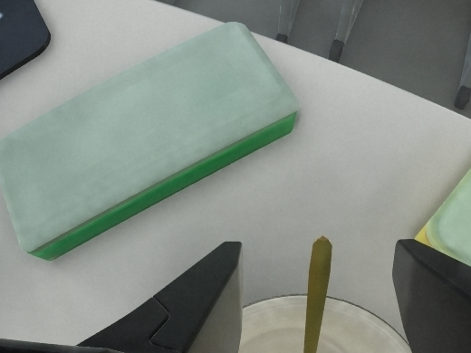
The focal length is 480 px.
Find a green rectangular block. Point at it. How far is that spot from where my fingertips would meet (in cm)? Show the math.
Where the fingertips would meet: at (319, 262), depth ~ 11.0 cm
Green rectangular block: at (43, 166), depth ~ 22.2 cm
Ahead = object depth - fingertip depth = 22.2 - 11.0 = 11.2 cm
Right of the fingertips ~ -12.7 cm
Down from the fingertips ~ -2.8 cm
Distance = sqrt(ahead**2 + right**2 + down**2) = sqrt(11.2**2 + (-12.7)**2 + (-2.8)**2) = 17.2 cm
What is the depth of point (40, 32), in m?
0.291
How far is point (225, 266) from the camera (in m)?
0.089
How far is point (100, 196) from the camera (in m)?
0.222
